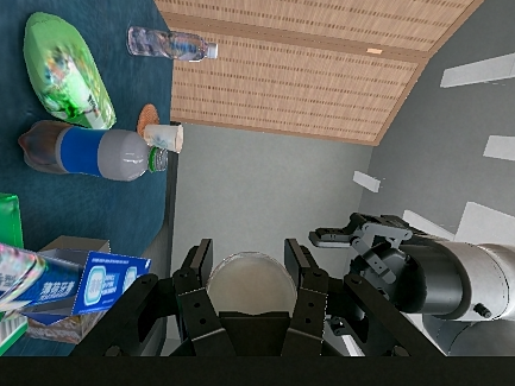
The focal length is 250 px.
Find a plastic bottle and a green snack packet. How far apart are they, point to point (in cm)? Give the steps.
Plastic bottle: pixel (76, 156), depth: about 26.7 cm
Green snack packet: pixel (66, 97), depth: about 27.6 cm
Offset across the image: about 6.9 cm
Depth offset = 27.6 - 26.7 = 0.9 cm
Distance = sqrt(offset across the image^2 + depth offset^2) = sqrt(6.9^2 + 0.9^2) = 7.0 cm
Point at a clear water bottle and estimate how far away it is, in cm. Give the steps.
Position in the image: (176, 46)
Edges: (128, 39), (206, 49)
Size in the image = sqrt((206 - 128)^2 + (49 - 39)^2) = 79 px
Physical size: about 15.1 cm
Distance = focal length * physical size / size in the image = 250 * 15.1 / 79 = 47.8 cm
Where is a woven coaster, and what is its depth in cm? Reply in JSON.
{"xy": [150, 115], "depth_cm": 63.0}
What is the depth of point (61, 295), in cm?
23.3
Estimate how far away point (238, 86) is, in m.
1.111
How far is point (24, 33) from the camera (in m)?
0.261
